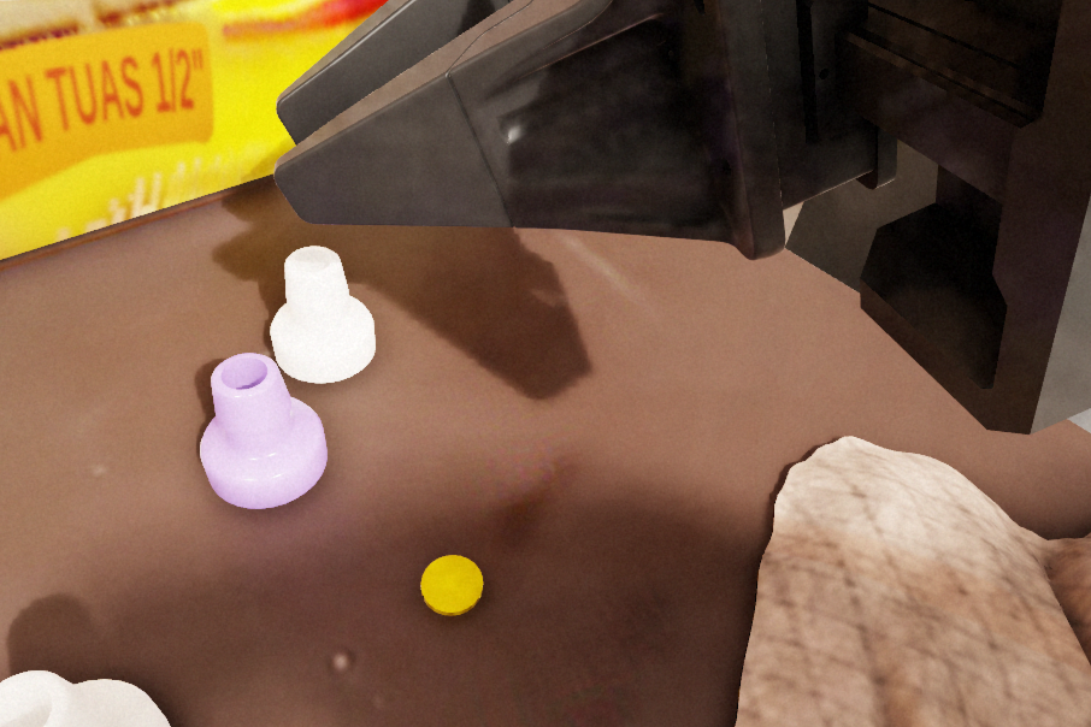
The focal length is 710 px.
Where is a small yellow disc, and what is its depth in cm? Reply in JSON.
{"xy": [452, 581], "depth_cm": 13.7}
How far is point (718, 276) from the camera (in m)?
0.222
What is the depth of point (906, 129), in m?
0.082
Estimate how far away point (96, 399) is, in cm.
16.3
